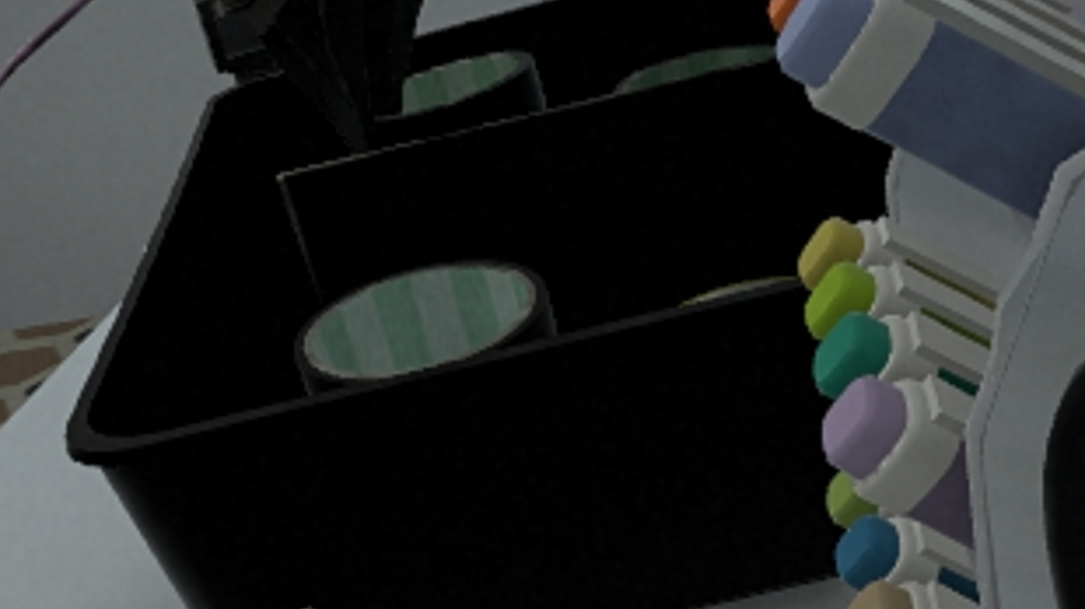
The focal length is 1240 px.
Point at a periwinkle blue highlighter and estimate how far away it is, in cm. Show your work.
Location: (978, 124)
Edges: (911, 156), (988, 14)
Size in the image = sqrt((988 - 911)**2 + (156 - 14)**2) = 162 px
Physical size ~ 1.6 cm
Depth = focal length * physical size / size in the image = 1240 * 1.6 / 162 = 12.2 cm
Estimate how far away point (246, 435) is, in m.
0.306
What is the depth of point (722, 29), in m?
0.648
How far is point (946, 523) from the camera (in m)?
0.149
